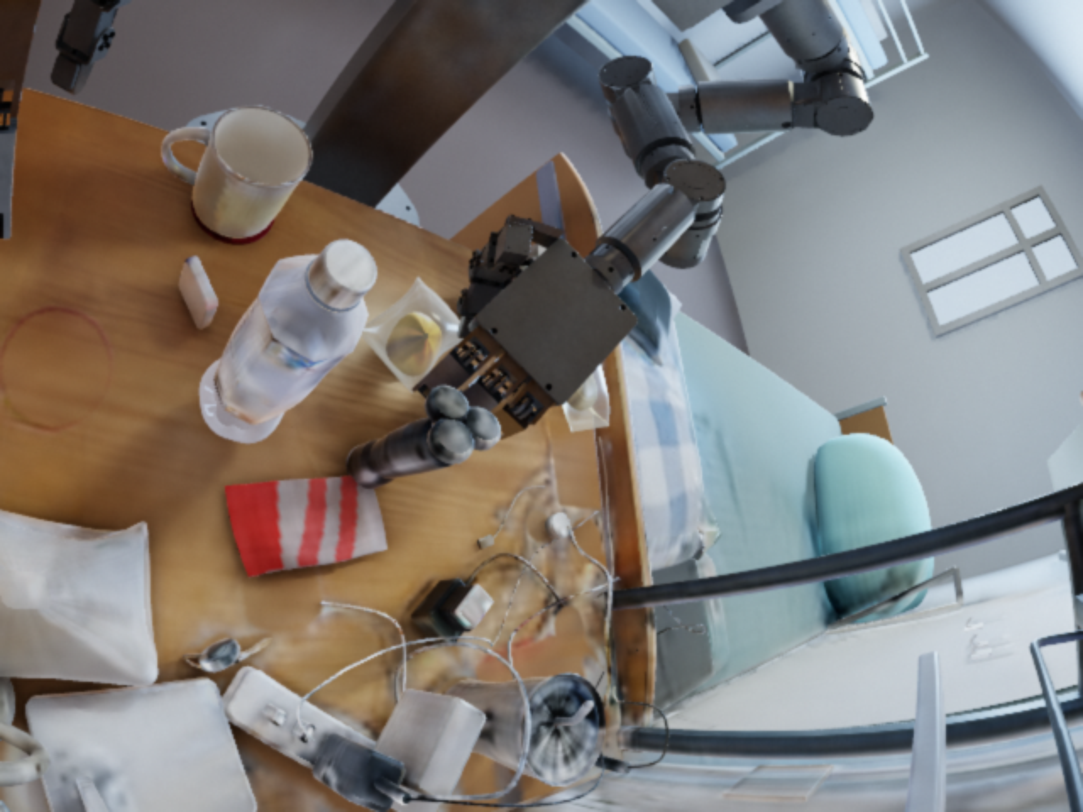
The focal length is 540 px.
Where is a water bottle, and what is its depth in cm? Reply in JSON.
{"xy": [288, 366], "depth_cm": 26.0}
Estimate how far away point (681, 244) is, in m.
0.531
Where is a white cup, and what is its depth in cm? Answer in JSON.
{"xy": [227, 203], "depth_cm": 35.0}
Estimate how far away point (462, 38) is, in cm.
48.8
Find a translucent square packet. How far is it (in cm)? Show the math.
Location: (406, 340)
Endpoints: (390, 306), (438, 359)
Size in pixels = √((438 - 390)² + (359 - 306)²) = 72 px
True size ≈ 6.4 cm
Distance = focal length × true size / size in pixels = 540 × 6.4 / 72 = 48.0 cm
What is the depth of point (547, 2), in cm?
45.4
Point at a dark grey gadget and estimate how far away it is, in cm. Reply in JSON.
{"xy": [418, 438], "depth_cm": 34.4}
